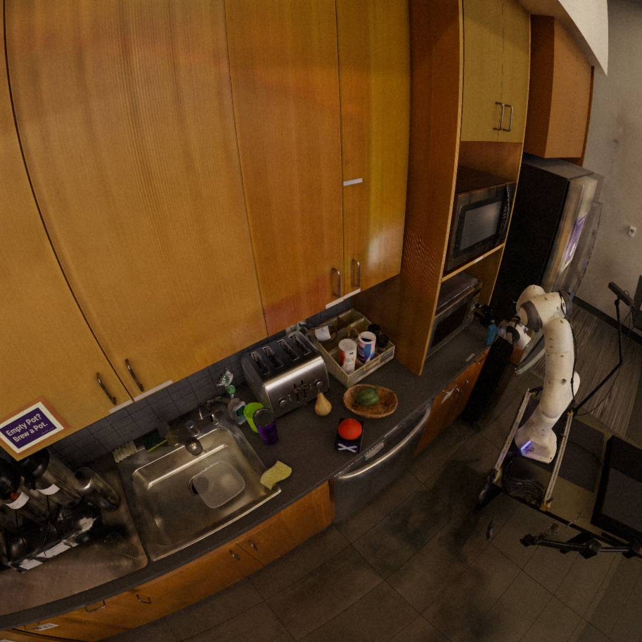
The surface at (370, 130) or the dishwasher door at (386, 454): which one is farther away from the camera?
Of the surface at (370, 130) and the dishwasher door at (386, 454), the more remote from the camera is the dishwasher door at (386, 454).

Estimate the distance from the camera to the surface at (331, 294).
The surface at (331, 294) is at a depth of 108.7 centimetres.

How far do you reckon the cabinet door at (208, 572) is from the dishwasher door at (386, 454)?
The distance from the cabinet door at (208, 572) to the dishwasher door at (386, 454) is 93.5 centimetres.

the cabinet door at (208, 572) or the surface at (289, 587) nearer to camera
Comparing the cabinet door at (208, 572) and the surface at (289, 587), the smaller distance from the camera belongs to the cabinet door at (208, 572).

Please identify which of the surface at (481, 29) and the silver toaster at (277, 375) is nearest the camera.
Looking at the surface at (481, 29) and the silver toaster at (277, 375), what sits nearer the lens is the surface at (481, 29).

